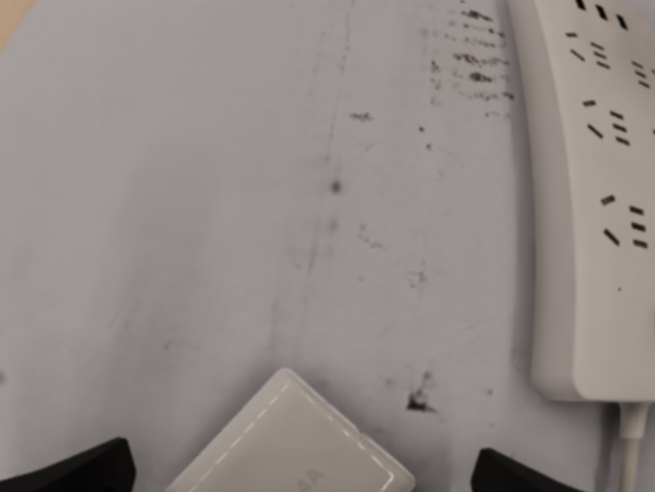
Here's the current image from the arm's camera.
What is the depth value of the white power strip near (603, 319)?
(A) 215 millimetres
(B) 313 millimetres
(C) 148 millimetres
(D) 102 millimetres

D

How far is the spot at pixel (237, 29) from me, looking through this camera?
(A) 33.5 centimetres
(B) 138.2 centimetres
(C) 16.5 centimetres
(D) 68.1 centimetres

C

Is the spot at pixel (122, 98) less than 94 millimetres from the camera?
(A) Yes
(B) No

B

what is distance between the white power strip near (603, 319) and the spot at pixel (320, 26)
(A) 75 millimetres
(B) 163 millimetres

B

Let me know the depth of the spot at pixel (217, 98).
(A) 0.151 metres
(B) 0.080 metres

A

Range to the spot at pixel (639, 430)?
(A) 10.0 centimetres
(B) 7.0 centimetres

A

